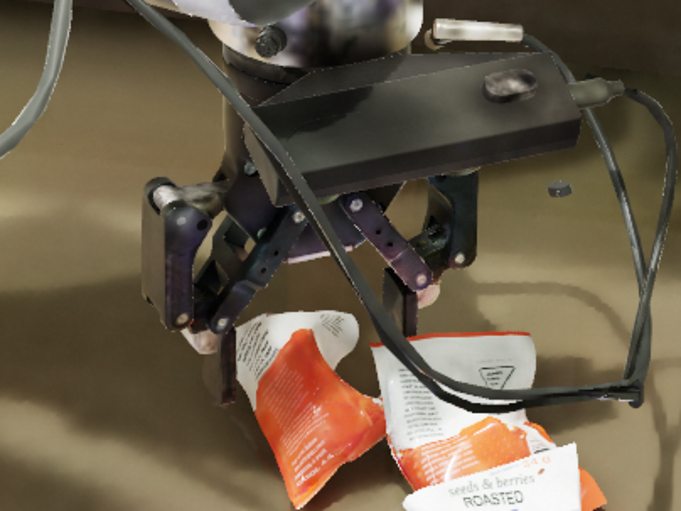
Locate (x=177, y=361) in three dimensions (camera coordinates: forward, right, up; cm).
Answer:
(178.4, -7.2, -4.7)

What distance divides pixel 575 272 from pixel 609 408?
9.5 cm

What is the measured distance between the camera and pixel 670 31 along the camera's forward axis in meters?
1.931

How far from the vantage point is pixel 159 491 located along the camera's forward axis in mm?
1718

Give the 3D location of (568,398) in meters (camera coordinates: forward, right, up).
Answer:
(1.600, 0.091, -0.057)

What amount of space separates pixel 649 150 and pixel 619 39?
0.232 ft

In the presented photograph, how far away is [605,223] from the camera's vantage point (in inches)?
72.99

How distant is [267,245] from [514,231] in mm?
221

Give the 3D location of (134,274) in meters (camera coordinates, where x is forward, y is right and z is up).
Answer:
(1.833, -0.094, -0.008)

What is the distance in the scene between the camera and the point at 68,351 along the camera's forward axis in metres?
1.791

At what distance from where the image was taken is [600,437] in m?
1.739

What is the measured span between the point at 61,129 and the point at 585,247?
264mm

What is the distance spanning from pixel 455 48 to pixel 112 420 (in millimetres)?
311

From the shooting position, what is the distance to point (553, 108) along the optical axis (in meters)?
1.583

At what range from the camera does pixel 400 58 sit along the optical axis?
1601mm

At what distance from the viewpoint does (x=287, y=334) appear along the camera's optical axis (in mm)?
1729

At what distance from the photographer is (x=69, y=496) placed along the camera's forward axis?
1.717 m
